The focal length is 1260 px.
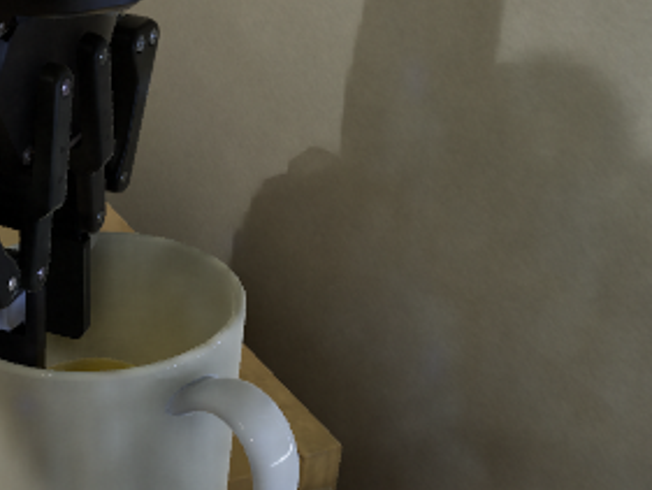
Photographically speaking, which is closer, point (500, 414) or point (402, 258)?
point (500, 414)

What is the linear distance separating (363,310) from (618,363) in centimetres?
19.6

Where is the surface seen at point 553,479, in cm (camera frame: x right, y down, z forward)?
(10.3, 10.7, 56.5)

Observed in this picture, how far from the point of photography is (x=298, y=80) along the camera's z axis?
715mm

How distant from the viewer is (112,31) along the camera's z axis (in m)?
0.41

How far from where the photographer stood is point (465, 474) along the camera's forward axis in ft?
2.04

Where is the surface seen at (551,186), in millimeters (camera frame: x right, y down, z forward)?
(98, -25, 544)

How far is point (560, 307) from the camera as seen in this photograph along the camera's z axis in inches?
21.55

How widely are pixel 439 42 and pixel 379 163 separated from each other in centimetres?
8.2

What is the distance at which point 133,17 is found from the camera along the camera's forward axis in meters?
0.43

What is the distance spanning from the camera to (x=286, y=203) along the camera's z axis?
743mm

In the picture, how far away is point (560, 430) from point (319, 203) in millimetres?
217

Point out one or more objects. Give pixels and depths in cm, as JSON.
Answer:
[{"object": "white cup", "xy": [84, 470], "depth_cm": 38.7}]

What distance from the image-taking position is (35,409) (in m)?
0.38

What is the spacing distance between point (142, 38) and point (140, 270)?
8.2cm

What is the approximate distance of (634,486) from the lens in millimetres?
519
